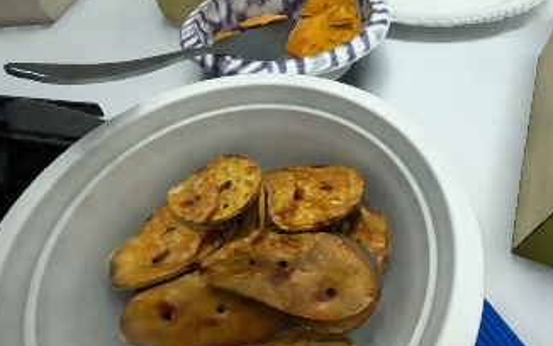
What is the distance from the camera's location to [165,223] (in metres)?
0.142

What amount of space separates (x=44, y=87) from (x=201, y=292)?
266mm

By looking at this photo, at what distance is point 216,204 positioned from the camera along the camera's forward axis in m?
0.134

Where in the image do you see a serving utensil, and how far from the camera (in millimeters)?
[273,46], 237 millimeters

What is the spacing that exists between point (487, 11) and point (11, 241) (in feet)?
1.081

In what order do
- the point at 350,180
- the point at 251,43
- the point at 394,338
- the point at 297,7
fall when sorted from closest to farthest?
the point at 394,338, the point at 350,180, the point at 251,43, the point at 297,7

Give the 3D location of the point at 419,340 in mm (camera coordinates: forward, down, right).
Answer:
(73, 45, 39)

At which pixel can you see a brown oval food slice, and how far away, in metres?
(131,265), 0.123 metres

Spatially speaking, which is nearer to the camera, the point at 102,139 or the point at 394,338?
the point at 394,338

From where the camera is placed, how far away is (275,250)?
0.369 ft

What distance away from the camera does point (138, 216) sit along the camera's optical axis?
149mm

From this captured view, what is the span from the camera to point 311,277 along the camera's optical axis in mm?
103

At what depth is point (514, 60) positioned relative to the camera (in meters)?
0.223

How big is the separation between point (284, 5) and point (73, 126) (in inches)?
7.82

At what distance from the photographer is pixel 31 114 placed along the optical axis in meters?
0.186

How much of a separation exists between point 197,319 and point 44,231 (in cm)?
6.2

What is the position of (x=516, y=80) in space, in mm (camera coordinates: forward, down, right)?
(208, -66, 176)

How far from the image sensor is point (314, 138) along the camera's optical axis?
0.485 feet
